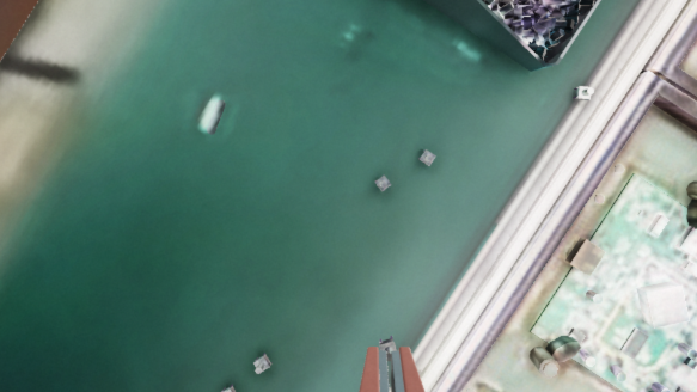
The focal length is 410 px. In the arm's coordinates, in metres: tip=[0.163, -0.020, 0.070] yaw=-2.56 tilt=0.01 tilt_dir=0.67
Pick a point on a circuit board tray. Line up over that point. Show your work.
Circuit board tray: at (647, 130)
Going straight down, the gripper lands at: (385, 321)
Gap right in the picture ≈ 0.138 m
Gap up in the picture ≈ 0.099 m
Picture right, in the arm's axes = (cos(yaw), sin(yaw)) = (cos(-2.56), sin(-2.56)) = (-0.836, -0.549)
Picture up, in the arm's axes = (-sin(yaw), cos(yaw)) = (0.549, -0.836)
Move = gap right × picture right + gap up × picture up = 0.138 × (-0.836, -0.549) + 0.099 × (0.549, -0.836) = (-0.061, -0.159) m
New position = tip + move = (0.163, -0.020) + (-0.061, -0.159) = (0.102, -0.179) m
Distance to move = √((-0.061)² + (-0.159)²) = 0.170 m
Lined up already (within 0.02 m)? 0.170 ≥ 0.02, so no
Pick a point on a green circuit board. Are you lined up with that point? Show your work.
Green circuit board: at (641, 279)
Going straight down, the gripper lands at: (385, 321)
Gap right in the picture ≈ 0.134 m
Gap up in the picture ≈ 0.021 m
Picture right, in the arm's axes = (cos(yaw), sin(yaw)) = (cos(-2.56), sin(-2.56)) = (-0.836, -0.549)
Picture up, in the arm's axes = (-sin(yaw), cos(yaw)) = (0.549, -0.836)
Move = gap right × picture right + gap up × picture up = 0.134 × (-0.836, -0.549) + 0.021 × (0.549, -0.836) = (-0.100, -0.091) m
New position = tip + move = (0.163, -0.020) + (-0.100, -0.091) = (0.063, -0.111) m
Distance to move = √((-0.100)² + (-0.091)²) = 0.135 m
Lined up (within 0.02 m)? 0.135 ≥ 0.02, so no
